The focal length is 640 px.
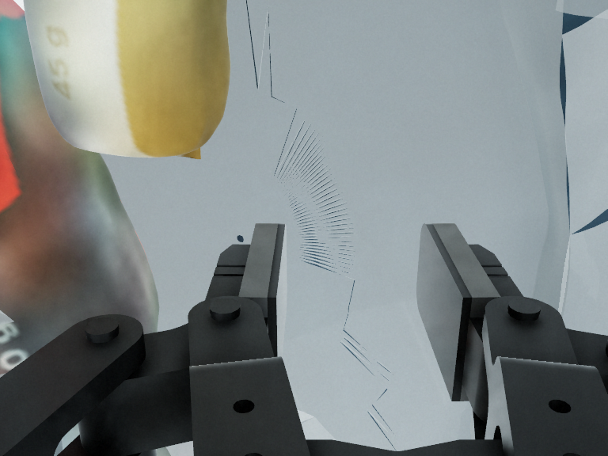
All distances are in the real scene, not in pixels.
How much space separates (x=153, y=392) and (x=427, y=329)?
0.066 m

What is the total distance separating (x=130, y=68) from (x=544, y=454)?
0.339 ft

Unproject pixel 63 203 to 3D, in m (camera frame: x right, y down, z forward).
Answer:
(-0.055, -0.006, 0.146)

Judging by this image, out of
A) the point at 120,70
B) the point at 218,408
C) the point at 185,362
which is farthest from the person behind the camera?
the point at 120,70

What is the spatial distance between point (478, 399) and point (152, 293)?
0.351ft

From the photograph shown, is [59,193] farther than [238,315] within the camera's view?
Yes

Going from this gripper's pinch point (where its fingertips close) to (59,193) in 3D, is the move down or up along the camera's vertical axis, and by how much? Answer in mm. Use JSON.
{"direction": "up", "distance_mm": 18}

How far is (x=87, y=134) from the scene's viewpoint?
0.461 feet

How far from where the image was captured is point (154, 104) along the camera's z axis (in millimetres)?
136

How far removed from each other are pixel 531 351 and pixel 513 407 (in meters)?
0.022

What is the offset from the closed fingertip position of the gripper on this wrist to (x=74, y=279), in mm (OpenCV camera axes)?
(-65, 2, 5)

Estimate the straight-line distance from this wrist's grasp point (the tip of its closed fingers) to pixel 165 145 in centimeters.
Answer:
5.2

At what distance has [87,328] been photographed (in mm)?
97

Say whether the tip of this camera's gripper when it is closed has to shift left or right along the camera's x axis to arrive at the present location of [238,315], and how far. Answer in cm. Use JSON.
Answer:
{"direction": "left", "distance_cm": 2.2}

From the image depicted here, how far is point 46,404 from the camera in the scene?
0.082 metres

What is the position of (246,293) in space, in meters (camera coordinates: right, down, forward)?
(-0.010, 0.011, 0.112)

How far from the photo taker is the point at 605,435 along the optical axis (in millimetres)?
70

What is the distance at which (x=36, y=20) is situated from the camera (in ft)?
0.419

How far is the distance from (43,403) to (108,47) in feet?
0.240

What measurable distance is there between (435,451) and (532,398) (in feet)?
0.043

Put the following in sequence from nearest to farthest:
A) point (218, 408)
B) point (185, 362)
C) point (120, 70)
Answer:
point (218, 408) → point (185, 362) → point (120, 70)

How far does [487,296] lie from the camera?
11.1 cm

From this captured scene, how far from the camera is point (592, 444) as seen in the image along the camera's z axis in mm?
69

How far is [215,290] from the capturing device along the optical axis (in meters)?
0.121

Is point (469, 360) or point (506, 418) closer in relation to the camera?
point (506, 418)

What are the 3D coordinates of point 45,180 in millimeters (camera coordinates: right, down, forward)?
(-57, -11, 142)

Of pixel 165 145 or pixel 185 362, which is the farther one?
pixel 165 145
